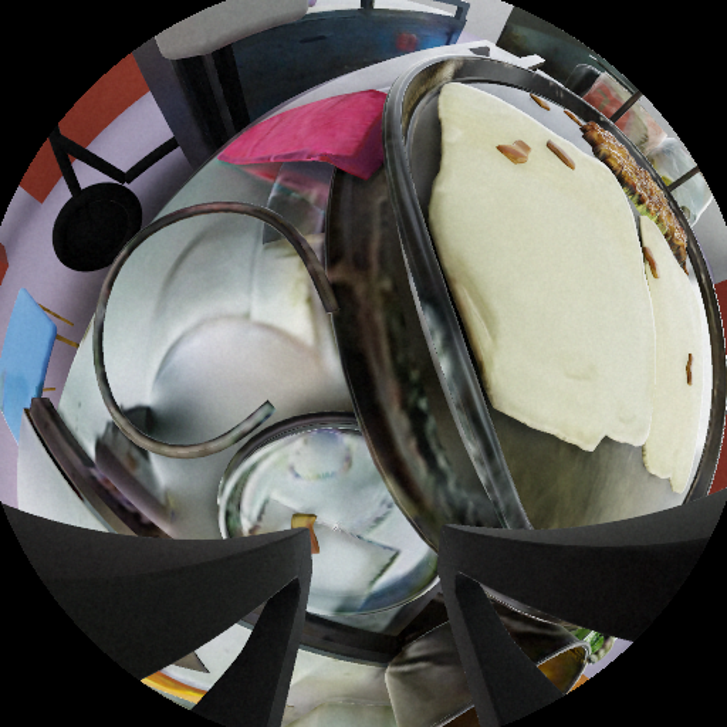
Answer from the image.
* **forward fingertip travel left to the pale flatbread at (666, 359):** 5.9 centimetres.
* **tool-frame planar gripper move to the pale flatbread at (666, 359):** Right by 25.7 centimetres, up by 5.8 centimetres.
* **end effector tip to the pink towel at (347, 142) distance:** 19.4 centimetres.
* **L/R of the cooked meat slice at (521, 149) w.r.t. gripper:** Right.
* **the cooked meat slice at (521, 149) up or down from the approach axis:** Up.
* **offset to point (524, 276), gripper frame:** Right by 7.3 centimetres, up by 9.4 centimetres, forward by 3.8 centimetres.
